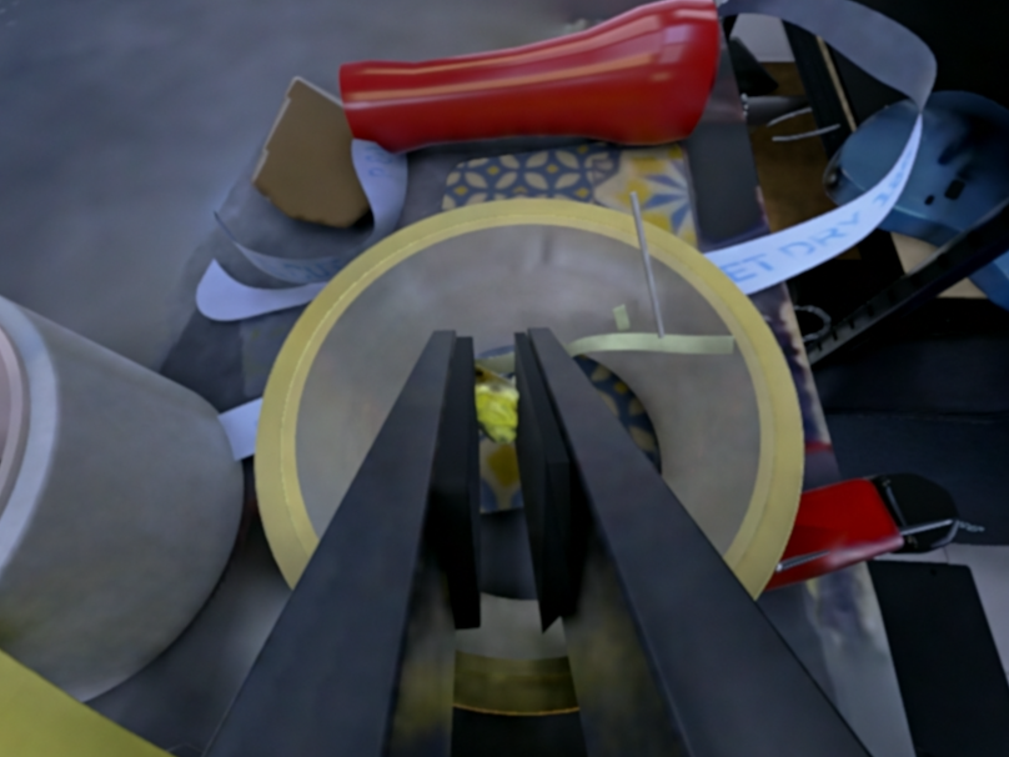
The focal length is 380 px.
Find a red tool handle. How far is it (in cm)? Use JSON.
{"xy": [567, 93], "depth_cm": 13.0}
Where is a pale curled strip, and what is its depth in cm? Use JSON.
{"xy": [216, 297], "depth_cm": 13.4}
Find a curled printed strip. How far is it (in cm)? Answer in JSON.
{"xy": [387, 179], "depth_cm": 14.2}
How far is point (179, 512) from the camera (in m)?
0.090
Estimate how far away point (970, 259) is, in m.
0.495
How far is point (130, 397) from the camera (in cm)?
8.6
